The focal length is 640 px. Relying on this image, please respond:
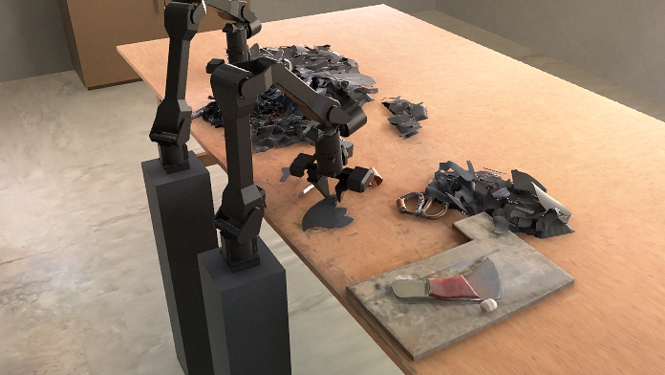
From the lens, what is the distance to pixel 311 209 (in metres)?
1.477

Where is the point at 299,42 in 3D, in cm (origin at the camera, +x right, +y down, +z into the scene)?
(-12.9, -56.7, 253.2)

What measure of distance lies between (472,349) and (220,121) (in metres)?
1.070

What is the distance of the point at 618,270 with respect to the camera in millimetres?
1298

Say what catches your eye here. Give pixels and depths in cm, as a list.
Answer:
- grey stone slab [422, 337]: 112.1 cm

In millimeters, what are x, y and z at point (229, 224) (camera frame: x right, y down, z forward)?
(-204, 73, 1284)

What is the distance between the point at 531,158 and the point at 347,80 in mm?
605

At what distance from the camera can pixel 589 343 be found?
1.122m

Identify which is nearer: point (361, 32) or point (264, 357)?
point (264, 357)

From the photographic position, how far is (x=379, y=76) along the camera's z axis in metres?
2.223

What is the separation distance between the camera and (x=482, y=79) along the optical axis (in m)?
2.187

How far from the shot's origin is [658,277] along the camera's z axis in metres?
1.275

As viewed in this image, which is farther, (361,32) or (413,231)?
(361,32)

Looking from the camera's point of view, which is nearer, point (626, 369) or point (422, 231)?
point (626, 369)

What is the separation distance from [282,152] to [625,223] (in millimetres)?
869

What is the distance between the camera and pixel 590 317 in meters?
1.180

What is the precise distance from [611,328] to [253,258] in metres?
0.692

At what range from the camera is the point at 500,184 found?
154.3 centimetres
